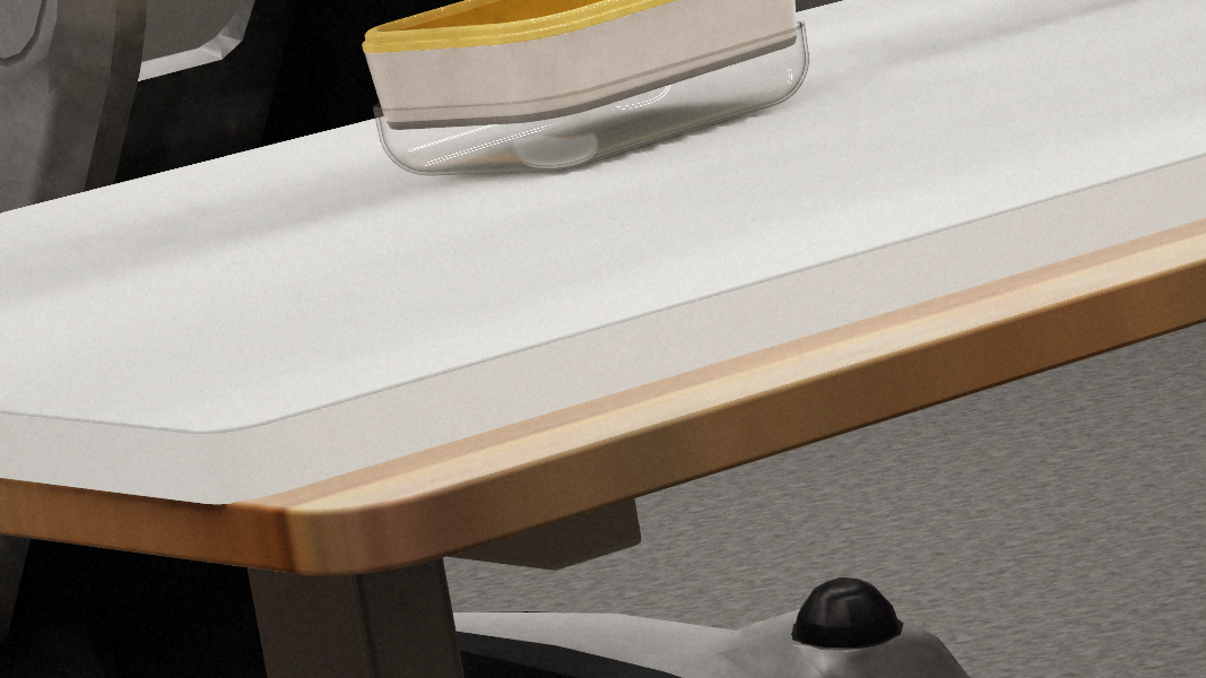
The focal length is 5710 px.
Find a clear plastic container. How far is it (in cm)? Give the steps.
Pixel: (690, 93)
Endpoints: (385, 152), (808, 69)
Span in the image = sqrt((808 - 385)^2 + (152 - 69)^2) = 431 px
Actual span: about 14.1 cm
Distance = focal length * actual span / span in the image = 5710 * 14.1 / 431 = 186.8 cm
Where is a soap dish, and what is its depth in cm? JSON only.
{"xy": [549, 42], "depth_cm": 177.9}
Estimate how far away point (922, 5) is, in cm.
209.0
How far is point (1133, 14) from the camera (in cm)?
195.3
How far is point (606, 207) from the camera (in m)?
1.70
